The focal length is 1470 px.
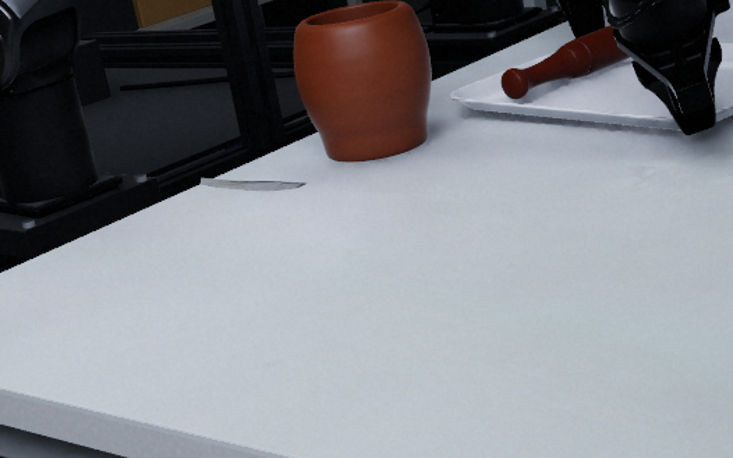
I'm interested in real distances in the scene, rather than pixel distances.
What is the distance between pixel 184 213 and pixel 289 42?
0.68 m

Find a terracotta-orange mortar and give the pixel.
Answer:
(378, 71)

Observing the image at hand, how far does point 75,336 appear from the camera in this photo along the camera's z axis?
2.809 feet

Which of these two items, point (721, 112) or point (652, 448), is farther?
point (721, 112)

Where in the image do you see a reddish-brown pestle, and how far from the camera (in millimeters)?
(579, 52), 1186 millimeters

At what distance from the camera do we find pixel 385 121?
1.09 metres

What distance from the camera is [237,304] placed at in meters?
0.86

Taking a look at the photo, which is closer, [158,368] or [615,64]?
[158,368]

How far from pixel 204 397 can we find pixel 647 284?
0.774ft

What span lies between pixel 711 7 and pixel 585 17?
0.34m

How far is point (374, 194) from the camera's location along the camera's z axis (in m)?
1.02

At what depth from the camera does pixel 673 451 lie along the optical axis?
59.0 centimetres

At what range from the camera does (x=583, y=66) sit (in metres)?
1.19

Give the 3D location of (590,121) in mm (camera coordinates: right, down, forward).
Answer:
(167, -80, 1102)

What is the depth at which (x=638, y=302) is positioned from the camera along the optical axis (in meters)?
0.75

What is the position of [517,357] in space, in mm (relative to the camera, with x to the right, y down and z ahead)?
(73, 62, 709)

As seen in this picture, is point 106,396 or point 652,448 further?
point 106,396

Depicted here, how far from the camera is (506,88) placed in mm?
1161

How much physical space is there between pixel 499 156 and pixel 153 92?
2.436 feet
